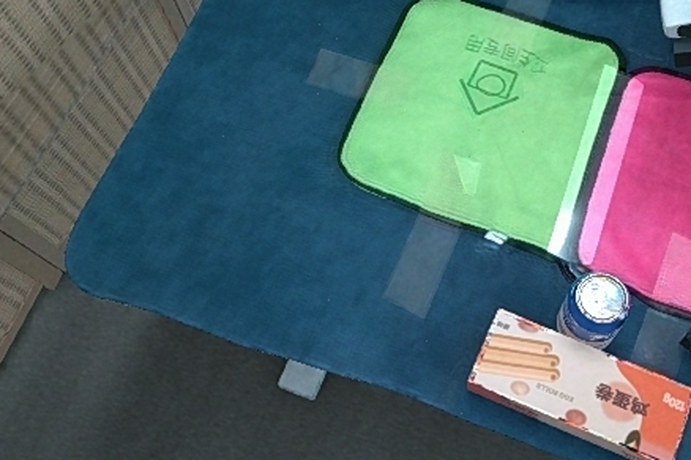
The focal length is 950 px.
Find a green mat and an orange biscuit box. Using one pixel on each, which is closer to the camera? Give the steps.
Green mat: pixel (546, 84), depth ≈ 116.6 cm
Orange biscuit box: pixel (595, 402), depth ≈ 96.4 cm
Depths: 96.4 < 116.6
Closer to the camera: orange biscuit box
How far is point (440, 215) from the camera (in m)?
1.096
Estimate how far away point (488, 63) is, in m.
1.177
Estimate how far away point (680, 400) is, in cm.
96.5
